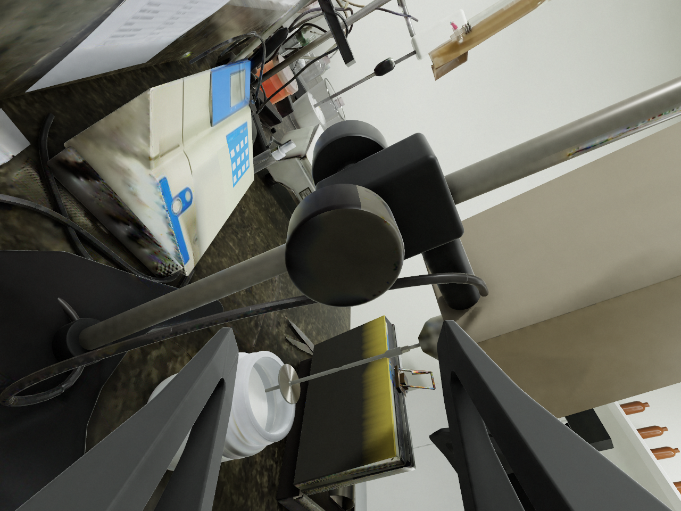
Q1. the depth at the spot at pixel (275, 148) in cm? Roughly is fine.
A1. 63 centimeters

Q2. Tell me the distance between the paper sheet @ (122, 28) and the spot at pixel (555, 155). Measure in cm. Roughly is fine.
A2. 34 centimeters

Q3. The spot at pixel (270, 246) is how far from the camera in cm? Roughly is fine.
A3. 64 centimeters

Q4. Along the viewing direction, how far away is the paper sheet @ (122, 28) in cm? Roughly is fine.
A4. 29 centimeters

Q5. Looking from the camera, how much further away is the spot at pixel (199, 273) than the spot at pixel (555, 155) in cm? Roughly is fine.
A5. 29 centimeters

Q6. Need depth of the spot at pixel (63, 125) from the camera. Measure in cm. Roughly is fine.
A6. 35 centimeters

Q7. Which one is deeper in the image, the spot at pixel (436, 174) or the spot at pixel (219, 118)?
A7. the spot at pixel (219, 118)

